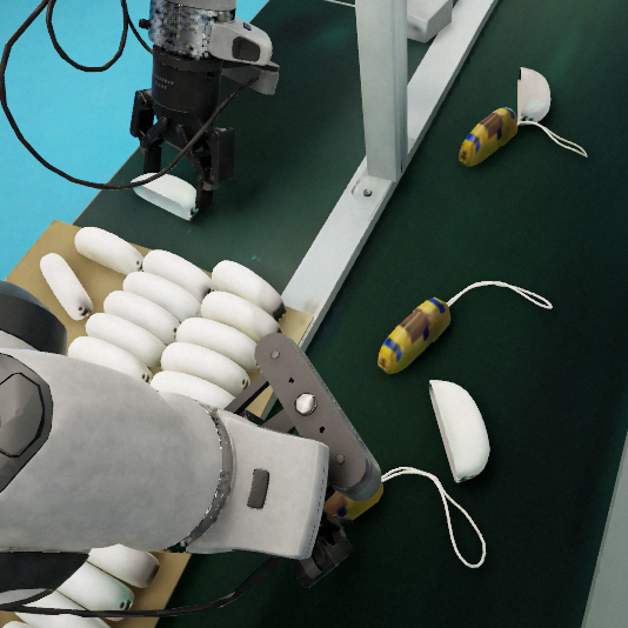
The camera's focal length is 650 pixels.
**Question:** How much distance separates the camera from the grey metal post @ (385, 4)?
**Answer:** 59.0 centimetres.

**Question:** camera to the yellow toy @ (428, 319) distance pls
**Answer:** 64.2 centimetres.

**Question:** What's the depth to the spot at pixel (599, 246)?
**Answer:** 71.5 centimetres.

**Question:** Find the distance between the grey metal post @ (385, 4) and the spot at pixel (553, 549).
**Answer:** 49.9 centimetres.

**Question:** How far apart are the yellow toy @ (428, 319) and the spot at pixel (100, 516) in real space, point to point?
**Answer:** 41.8 centimetres.

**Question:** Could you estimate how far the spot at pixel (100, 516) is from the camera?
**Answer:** 28.9 centimetres.

